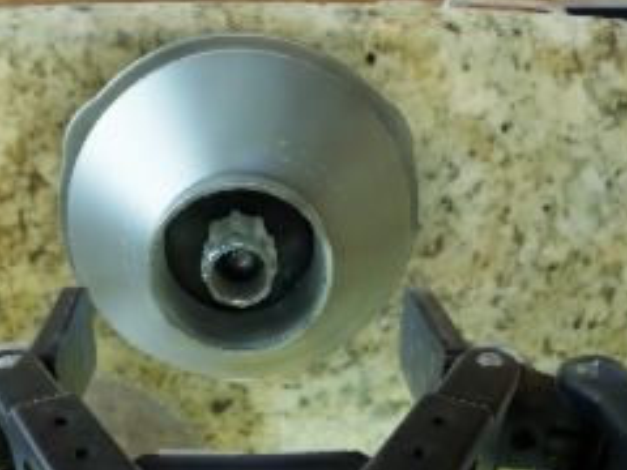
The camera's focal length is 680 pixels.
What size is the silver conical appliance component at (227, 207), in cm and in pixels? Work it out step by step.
Actual span ≈ 12.9 cm
Opposite edges: (58, 207), (418, 207)
Span in the image = 418 - 58 = 360 px
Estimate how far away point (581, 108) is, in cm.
27.5
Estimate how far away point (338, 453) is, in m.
0.096
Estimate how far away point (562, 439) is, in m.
0.109
